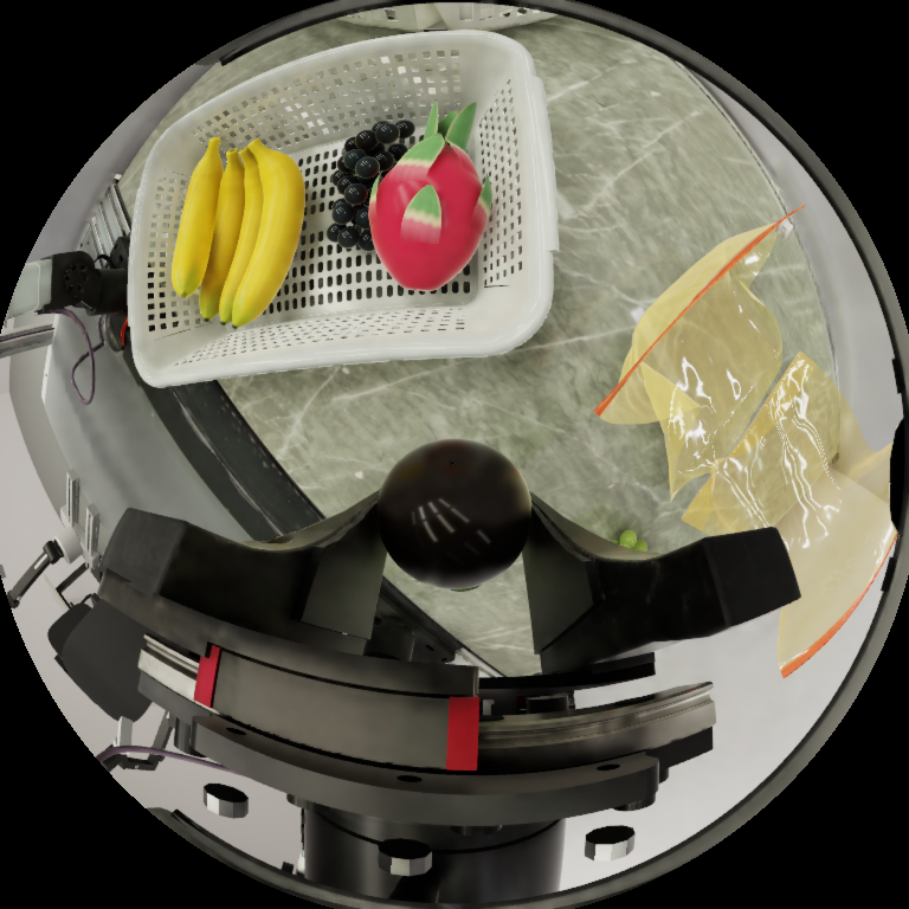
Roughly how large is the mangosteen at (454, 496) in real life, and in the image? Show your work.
Actual size ~ 5.7 cm
Endpoints: (454, 437), (454, 591)
Apparent size = 591 - 437 = 154 px
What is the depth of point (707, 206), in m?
0.196
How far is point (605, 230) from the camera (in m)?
0.226
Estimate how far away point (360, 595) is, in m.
0.101
